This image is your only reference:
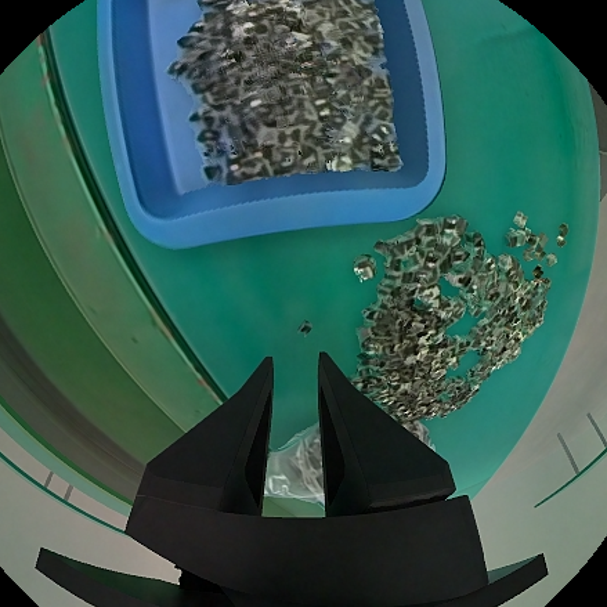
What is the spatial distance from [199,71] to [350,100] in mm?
57

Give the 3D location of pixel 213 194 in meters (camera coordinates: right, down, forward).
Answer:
(-0.033, -0.041, 0.089)

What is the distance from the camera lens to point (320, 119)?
7.7 centimetres

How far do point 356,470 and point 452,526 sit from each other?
0.079 feet

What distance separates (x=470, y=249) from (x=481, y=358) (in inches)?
3.34

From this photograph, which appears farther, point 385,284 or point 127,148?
point 385,284

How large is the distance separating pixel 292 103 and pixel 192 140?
40 millimetres

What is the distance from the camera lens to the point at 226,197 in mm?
86

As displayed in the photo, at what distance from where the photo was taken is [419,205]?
0.08 meters

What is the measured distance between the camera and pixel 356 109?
7.8 cm

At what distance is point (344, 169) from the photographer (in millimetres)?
88

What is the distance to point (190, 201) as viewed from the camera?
0.291 feet

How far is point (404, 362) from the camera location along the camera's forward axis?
13.5 cm

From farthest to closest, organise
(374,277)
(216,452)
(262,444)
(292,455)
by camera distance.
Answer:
(292,455), (374,277), (262,444), (216,452)

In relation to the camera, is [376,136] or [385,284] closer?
[376,136]

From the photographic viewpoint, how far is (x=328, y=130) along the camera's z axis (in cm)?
8.0

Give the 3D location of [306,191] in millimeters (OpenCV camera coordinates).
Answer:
(1, -37, 82)
